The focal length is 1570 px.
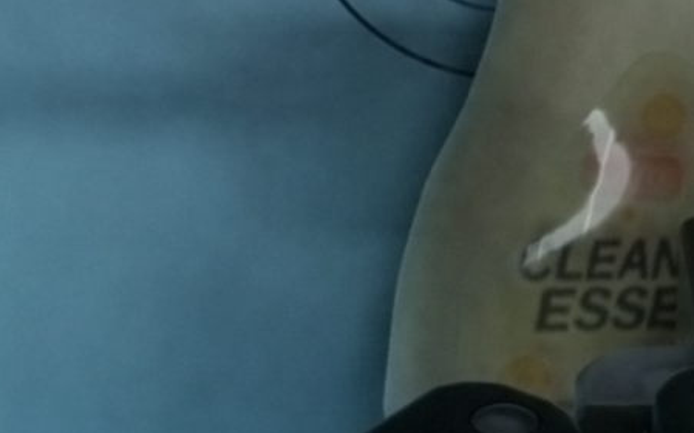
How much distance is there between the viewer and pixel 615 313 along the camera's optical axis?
0.179m

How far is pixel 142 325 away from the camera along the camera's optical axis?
21.3cm

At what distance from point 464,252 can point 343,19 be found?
36 millimetres

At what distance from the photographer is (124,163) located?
20.5cm

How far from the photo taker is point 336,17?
0.197 metres

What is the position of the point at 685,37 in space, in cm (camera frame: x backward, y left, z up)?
(-17.0, -3.7, 2.0)

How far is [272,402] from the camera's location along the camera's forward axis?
0.710ft

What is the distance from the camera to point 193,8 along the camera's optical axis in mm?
197

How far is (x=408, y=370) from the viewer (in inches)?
7.41

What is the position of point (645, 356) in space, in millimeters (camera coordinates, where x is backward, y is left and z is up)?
(-139, -27, -12)

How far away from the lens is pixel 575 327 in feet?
0.588

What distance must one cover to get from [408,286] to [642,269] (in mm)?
28

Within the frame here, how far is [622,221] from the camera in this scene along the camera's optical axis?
0.578 ft

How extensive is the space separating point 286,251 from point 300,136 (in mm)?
16

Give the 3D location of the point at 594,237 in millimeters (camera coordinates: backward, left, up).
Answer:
(-177, -28, -2)

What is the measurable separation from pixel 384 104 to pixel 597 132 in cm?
3.6

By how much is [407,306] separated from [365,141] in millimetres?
26

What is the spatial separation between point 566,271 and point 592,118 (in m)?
0.018
